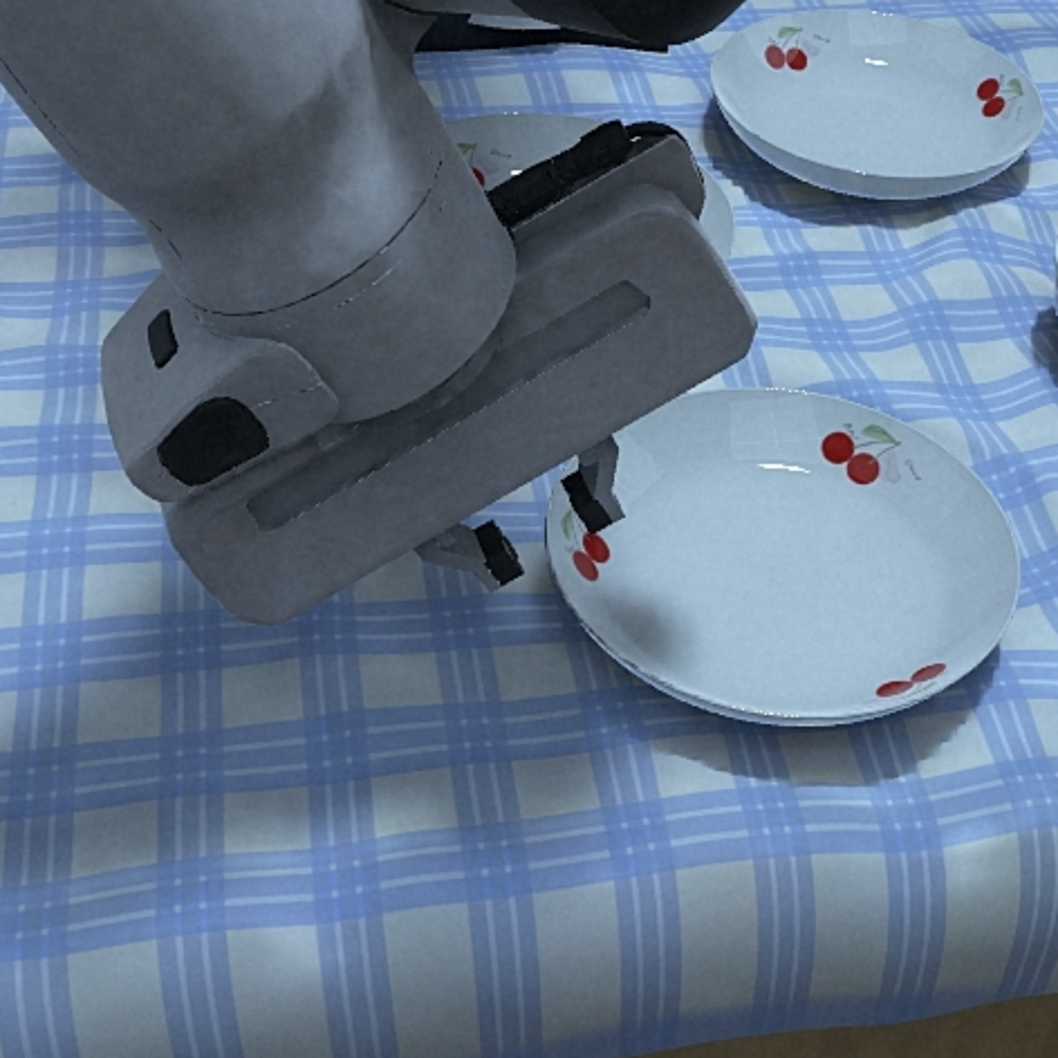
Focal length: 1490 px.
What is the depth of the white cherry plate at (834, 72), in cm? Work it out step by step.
Physical size ≈ 18.8 cm
Edge pixels: (711, 84), (1041, 125)
Apparent size = √((1041 - 711)² + (125 - 84)²) = 333 px
Depth = focal length · physical size / apparent size = 1490 · 18.8 / 333 = 84.1 cm
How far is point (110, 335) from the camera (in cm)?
45.6
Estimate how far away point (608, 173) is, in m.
0.441
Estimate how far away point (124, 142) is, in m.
0.350
